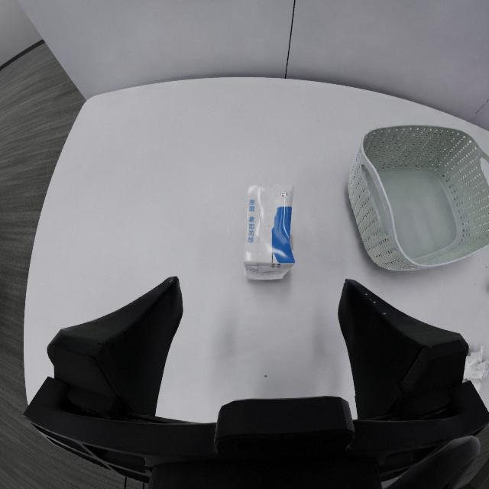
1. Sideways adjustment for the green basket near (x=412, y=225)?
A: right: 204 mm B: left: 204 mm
A: right: 204 mm
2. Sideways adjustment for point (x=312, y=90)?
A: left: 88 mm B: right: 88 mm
B: right: 88 mm
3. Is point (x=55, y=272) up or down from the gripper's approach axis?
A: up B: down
B: down
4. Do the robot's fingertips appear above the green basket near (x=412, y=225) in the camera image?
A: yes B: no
B: no
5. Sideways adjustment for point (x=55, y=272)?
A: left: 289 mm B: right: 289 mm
A: left: 289 mm
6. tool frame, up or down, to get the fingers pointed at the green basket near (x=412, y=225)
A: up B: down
B: down
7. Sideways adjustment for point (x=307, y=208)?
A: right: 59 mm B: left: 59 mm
A: right: 59 mm
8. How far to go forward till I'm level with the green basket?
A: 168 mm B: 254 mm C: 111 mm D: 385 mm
A: 168 mm
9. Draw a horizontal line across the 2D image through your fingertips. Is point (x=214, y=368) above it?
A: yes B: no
B: no
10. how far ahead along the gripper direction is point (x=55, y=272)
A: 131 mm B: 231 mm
A: 131 mm
